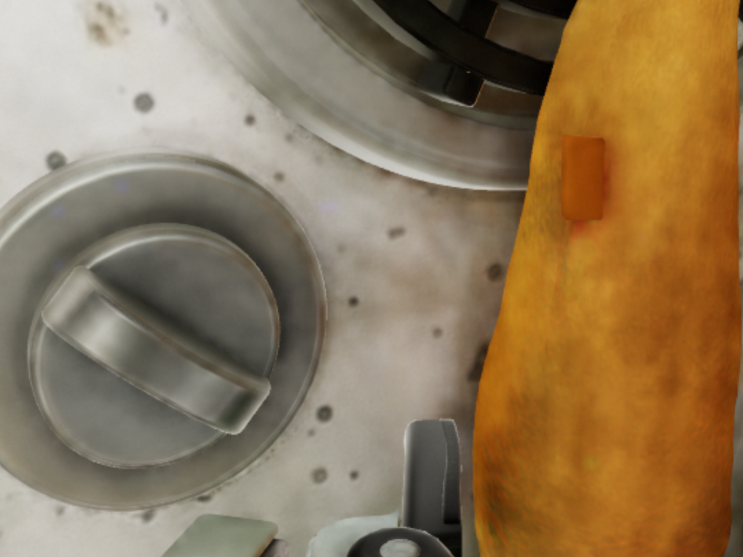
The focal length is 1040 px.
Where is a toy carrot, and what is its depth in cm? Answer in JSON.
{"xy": [634, 259], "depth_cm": 13.3}
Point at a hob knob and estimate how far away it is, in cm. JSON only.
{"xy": [124, 352], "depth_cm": 13.2}
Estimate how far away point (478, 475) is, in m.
0.162
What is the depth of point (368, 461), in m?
0.171
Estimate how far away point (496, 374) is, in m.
0.155
